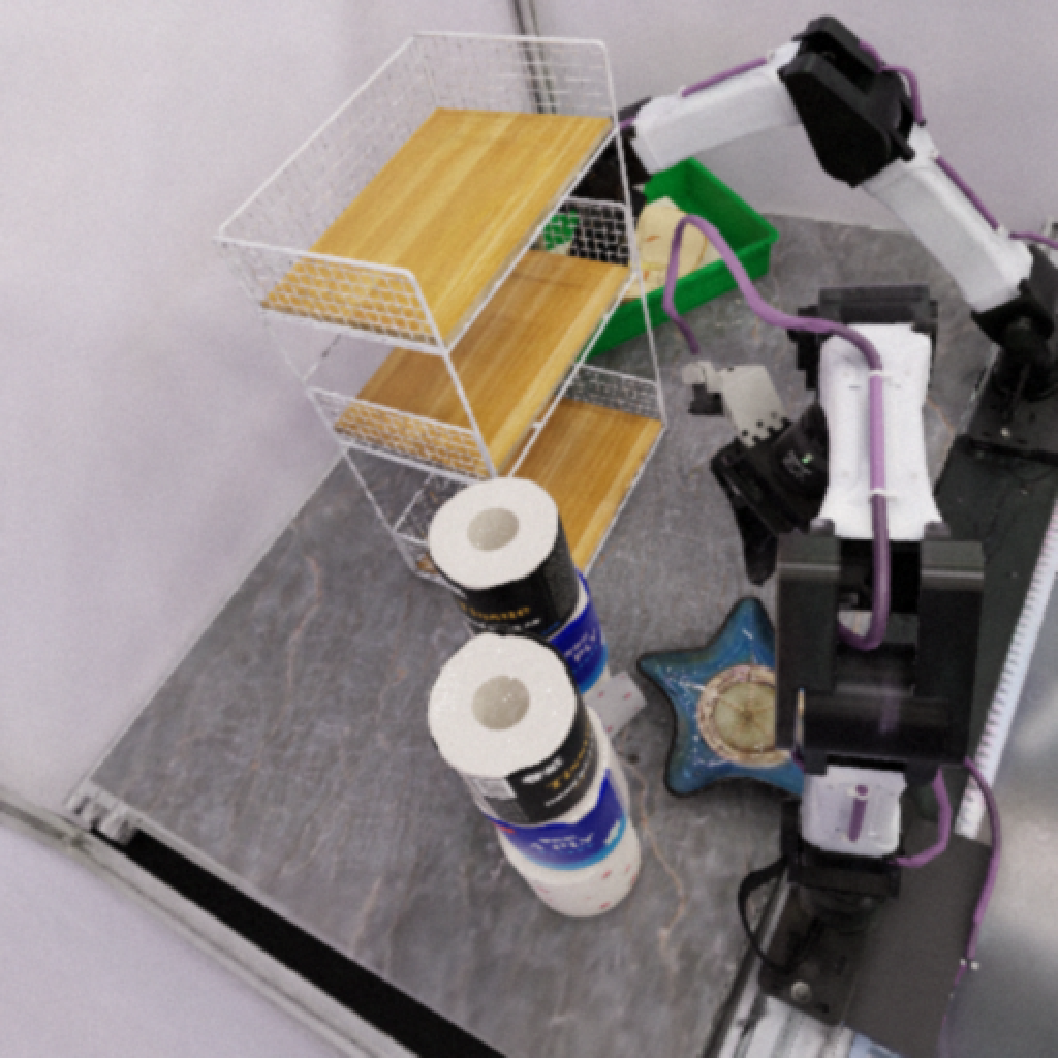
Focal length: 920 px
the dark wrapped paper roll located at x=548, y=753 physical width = 95 mm
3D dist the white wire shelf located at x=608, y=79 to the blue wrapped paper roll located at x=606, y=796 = 590 mm
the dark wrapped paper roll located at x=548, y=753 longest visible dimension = 143 mm
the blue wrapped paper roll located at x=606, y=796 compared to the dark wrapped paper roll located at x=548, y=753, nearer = the dark wrapped paper roll
